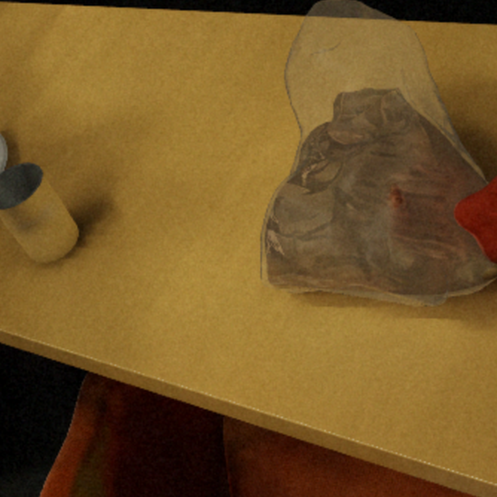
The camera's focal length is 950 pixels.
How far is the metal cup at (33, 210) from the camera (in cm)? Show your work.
Actual size ≈ 9.7 cm
Opposite edges: (2, 172), (68, 252)
Size in the image = √((68 − 2)² + (252 − 172)²) = 104 px
Depth = focal length × actual size ÷ size in the image = 950 × 9.7 ÷ 104 = 88.6 cm
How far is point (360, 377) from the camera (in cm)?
70.2
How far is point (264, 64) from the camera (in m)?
1.01
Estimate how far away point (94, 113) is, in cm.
105.0
